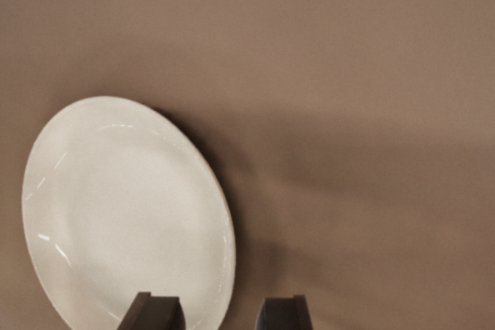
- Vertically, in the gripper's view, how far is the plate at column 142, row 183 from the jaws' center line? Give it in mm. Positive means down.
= -19
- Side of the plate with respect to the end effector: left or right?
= left
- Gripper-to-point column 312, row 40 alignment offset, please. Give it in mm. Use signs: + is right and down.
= (45, -110)
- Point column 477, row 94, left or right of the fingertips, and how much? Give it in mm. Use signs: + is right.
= 125
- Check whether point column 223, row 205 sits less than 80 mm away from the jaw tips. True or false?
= false
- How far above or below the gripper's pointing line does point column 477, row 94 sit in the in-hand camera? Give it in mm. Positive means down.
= -80
